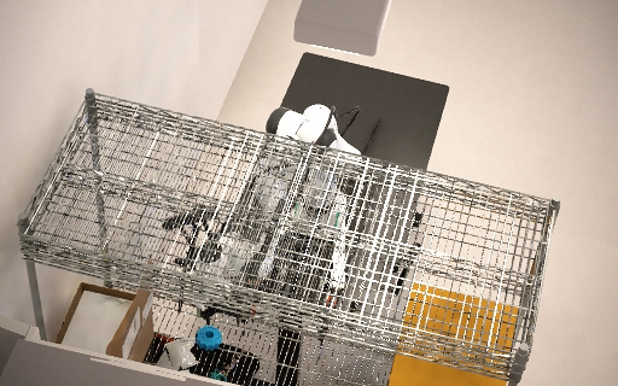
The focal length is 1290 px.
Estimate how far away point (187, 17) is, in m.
4.86
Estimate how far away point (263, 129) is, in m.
5.77
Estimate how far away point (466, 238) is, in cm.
542.0
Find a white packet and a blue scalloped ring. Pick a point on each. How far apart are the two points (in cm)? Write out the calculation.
White packet: pixel (182, 352), depth ≈ 408.2 cm
Blue scalloped ring: pixel (209, 340), depth ≈ 411.9 cm
Difference across the image ≈ 8.8 cm
Depth difference = 411.9 - 408.2 = 3.7 cm
Total distance = √(difference across the image² + depth difference²) = √(8.8² + 3.7²) = 9.5 cm
